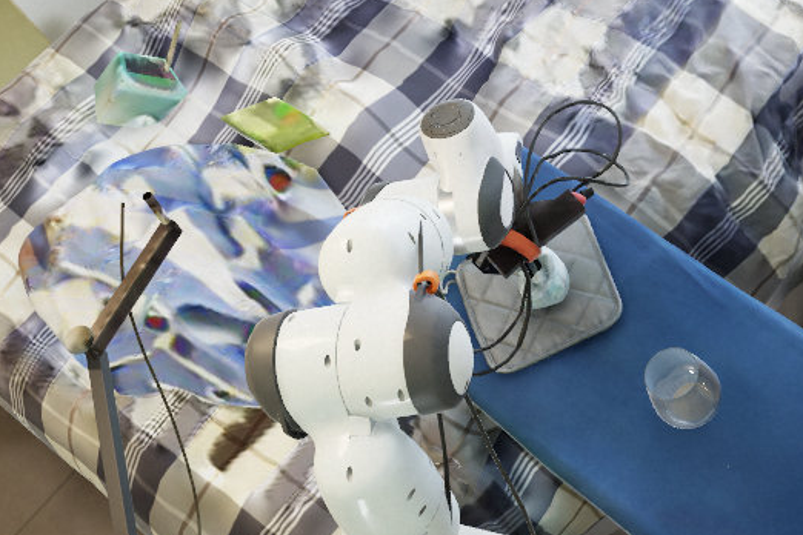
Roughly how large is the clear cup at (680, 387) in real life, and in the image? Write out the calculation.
Actual size ≈ 10.8 cm
Edge pixels: (650, 358), (710, 417)
Size in the image = √((710 - 650)² + (417 - 358)²) = 84 px
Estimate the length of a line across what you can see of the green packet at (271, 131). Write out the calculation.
Actual size ≈ 8.9 cm
Edge pixels: (262, 147), (288, 104)
Size in the image = √((288 - 262)² + (147 - 104)²) = 50 px
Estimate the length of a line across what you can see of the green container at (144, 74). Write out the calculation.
Actual size ≈ 14.8 cm
Edge pixels: (98, 78), (173, 73)
Size in the image = √((173 - 98)² + (78 - 73)²) = 75 px
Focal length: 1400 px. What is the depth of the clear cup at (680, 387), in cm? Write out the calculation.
Depth = focal length · actual size / size in the image = 1400 · 10.8 / 84 = 180.0 cm
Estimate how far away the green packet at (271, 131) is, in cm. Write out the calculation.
Depth = focal length · actual size / size in the image = 1400 · 8.9 / 50 = 249.2 cm
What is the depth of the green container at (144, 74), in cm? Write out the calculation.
Depth = focal length · actual size / size in the image = 1400 · 14.8 / 75 = 276.3 cm
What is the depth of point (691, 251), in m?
2.300
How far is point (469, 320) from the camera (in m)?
2.015
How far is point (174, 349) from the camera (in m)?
2.338
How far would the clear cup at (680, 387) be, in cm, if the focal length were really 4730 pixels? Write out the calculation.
Depth = focal length · actual size / size in the image = 4730 · 10.8 / 84 = 608.1 cm
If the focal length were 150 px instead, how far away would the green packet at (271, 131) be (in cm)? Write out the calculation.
Depth = focal length · actual size / size in the image = 150 · 8.9 / 50 = 26.7 cm
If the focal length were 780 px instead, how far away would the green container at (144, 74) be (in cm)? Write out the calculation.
Depth = focal length · actual size / size in the image = 780 · 14.8 / 75 = 153.9 cm
